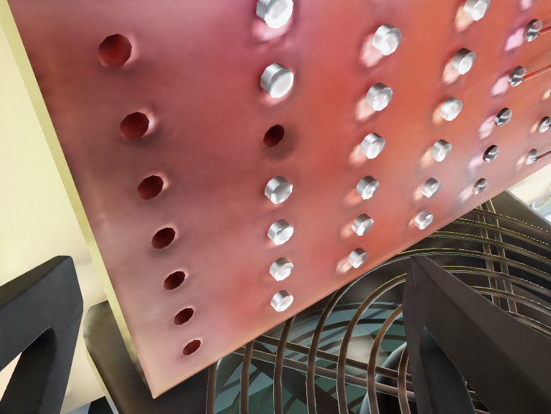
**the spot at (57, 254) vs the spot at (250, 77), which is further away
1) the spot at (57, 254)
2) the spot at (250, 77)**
1) the spot at (57, 254)

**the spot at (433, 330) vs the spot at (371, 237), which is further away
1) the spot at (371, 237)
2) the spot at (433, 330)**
1) the spot at (371, 237)

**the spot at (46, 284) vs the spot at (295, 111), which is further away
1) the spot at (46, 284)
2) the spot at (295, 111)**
2) the spot at (295, 111)

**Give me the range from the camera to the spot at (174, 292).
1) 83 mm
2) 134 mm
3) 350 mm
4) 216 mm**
2) 134 mm

